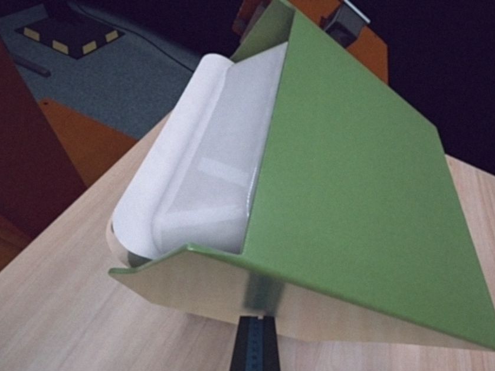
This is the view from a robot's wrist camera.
For the point at (471,197), give the up-or-down offset from the gripper's boresight in the wrist image. Give it in mm.
Answer:
up 21
From fingertips to the point at (394,126), what's the distance? Give it in mm. Just the number.
Answer:
133
Left or right of the gripper: the point at (471,197)?
Answer:
right
Can you tell me the distance from the gripper's fingers to the point at (7,302)? Give it in mm. Just the number.
Answer:
201
How much reach is still needed along the approach axis to get level with the point at (471,197)? Give it in mm. Just the number.
Answer:
265
